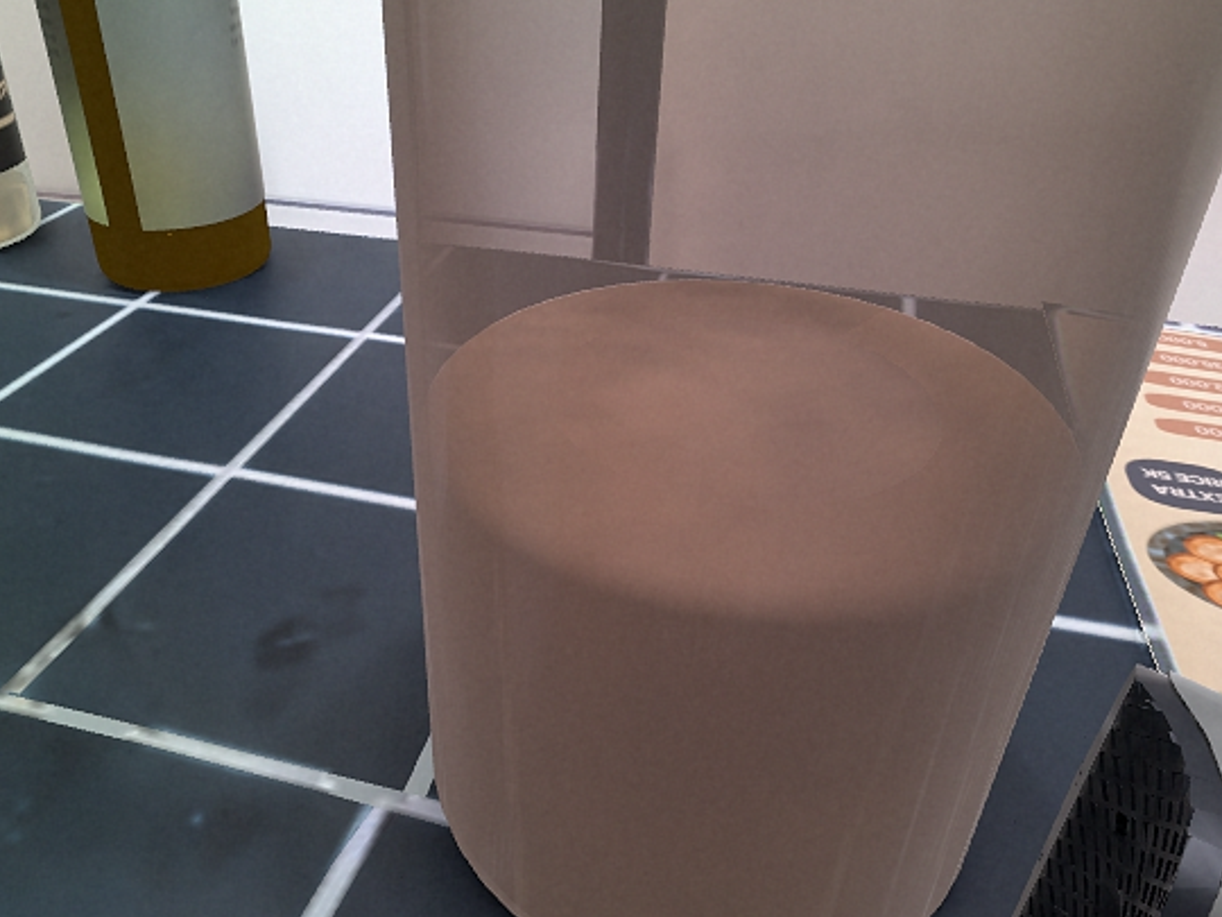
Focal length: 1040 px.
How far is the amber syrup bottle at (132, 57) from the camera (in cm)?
38.3
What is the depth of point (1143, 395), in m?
0.34
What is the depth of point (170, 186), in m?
0.40
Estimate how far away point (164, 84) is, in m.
0.38
